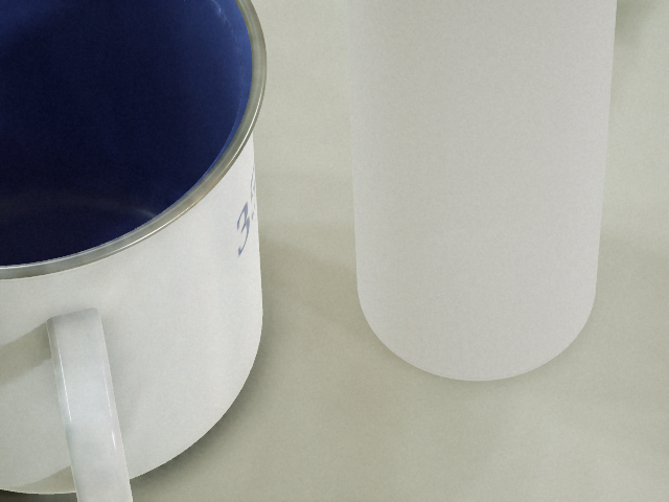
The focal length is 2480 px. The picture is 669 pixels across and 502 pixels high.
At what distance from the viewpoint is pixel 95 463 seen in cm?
45.6

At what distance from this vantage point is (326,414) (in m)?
0.535

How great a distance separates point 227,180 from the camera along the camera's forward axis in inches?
18.75

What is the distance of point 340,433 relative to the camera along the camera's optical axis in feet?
1.746

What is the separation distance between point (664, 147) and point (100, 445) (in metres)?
0.181

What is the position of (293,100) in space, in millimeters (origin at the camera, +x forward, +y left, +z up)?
(590, 10, 36)

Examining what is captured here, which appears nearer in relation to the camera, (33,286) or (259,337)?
(33,286)

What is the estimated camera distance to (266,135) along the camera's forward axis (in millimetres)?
584

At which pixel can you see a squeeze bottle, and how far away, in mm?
(435, 250), 502 mm

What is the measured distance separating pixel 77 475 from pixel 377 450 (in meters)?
0.092

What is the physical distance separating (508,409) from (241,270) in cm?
7.1

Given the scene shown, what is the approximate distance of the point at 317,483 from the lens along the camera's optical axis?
0.525 meters

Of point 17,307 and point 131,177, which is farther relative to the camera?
point 131,177

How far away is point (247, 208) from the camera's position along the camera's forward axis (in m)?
0.497

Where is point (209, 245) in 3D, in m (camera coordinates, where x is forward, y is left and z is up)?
(0.481, 0.024, 0.001)

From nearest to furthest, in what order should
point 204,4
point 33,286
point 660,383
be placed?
point 33,286 < point 204,4 < point 660,383

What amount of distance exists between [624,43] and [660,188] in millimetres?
45

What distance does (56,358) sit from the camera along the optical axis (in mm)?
463
